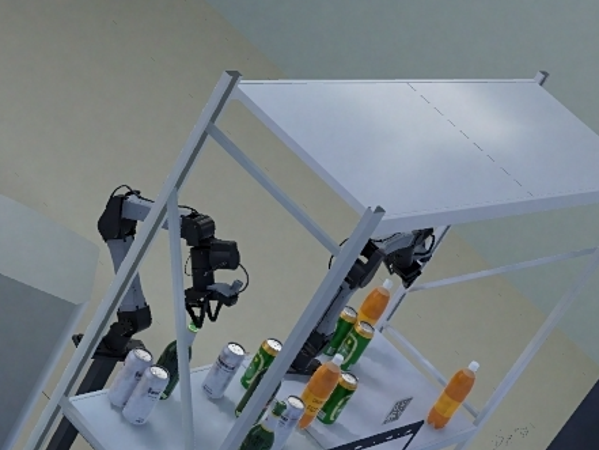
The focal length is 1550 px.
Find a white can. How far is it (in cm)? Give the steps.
Location: (143, 360)
Edge pixels: (111, 402), (146, 349)
Size in pixels = √((146 - 111)² + (402 - 349)²) = 64 px
Real size ≈ 16.7 cm
Distance = focal length · real size / size in pixels = 1550 · 16.7 / 64 = 404.5 cm
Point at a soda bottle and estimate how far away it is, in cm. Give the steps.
Location: (443, 416)
Edge pixels: (433, 426), (476, 361)
Size in pixels = √((476 - 433)² + (426 - 361)²) = 78 px
Real size ≈ 25.0 cm
Distance = focal length · real size / size in pixels = 1550 · 25.0 / 78 = 496.8 cm
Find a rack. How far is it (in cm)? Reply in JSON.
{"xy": [201, 132], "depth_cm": 347.7}
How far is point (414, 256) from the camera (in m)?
4.72
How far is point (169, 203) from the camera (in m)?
3.57
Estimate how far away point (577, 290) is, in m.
4.68
